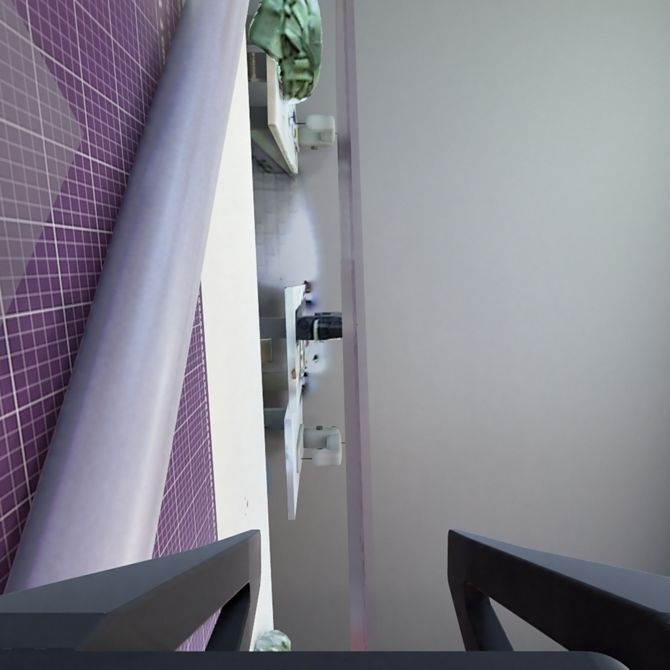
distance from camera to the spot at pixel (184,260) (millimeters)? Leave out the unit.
313
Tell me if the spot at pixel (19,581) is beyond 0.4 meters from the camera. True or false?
False
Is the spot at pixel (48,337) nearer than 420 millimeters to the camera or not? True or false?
True
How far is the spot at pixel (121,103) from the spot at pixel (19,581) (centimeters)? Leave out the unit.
33.8
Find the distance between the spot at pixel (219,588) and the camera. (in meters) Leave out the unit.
0.078
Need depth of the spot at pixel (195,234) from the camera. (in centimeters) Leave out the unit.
33.2
